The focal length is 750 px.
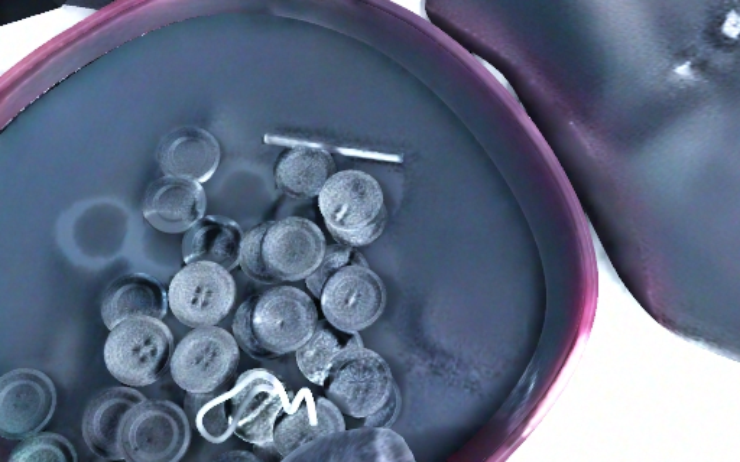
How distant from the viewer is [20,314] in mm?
278

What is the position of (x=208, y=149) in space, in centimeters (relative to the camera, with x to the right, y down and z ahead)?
(-6.4, -3.3, 30.1)

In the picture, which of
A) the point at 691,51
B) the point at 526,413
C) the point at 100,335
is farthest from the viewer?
the point at 691,51

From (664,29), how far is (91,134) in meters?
0.242

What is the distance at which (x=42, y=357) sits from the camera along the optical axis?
273mm

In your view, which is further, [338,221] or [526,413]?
[338,221]

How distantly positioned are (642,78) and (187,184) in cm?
19.0

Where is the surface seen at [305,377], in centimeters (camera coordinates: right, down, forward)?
(-2.3, 5.3, 27.5)

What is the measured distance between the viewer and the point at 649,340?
0.290 meters

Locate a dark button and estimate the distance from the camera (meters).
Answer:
[243,337], 0.275 meters

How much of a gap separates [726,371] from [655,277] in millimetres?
45

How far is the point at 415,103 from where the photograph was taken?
315 millimetres

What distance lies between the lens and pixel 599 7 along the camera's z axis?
31.4 cm

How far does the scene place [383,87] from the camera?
317 millimetres

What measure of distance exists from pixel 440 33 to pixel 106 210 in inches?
5.82

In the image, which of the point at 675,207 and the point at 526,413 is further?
the point at 675,207

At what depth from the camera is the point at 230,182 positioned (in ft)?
0.984

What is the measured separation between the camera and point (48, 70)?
30.8cm
